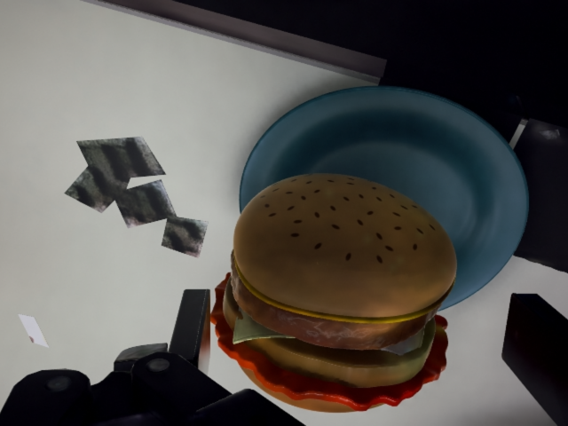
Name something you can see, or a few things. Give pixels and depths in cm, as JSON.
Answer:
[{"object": "toy burger", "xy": [364, 283], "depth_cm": 14.6}]

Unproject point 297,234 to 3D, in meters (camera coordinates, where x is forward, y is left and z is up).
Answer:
(0.153, -0.004, -0.006)

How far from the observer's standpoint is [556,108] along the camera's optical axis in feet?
0.660

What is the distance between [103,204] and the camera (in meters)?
0.245

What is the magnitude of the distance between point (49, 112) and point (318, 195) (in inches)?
5.12

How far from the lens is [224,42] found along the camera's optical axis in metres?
0.196

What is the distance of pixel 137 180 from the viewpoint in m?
0.234

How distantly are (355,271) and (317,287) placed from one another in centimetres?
1.1

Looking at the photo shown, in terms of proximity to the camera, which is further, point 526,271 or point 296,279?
point 526,271

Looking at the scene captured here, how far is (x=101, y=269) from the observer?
0.266 metres

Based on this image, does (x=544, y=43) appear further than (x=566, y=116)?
Yes

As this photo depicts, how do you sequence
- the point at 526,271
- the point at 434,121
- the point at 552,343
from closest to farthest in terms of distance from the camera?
the point at 552,343, the point at 434,121, the point at 526,271

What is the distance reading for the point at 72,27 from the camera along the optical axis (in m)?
0.205

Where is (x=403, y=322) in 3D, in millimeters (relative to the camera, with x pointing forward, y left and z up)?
(152, -33, -30)

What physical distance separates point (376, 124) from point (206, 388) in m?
0.117

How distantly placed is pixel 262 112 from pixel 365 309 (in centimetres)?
9.1

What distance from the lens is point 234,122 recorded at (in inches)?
8.29

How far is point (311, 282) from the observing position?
0.485 ft
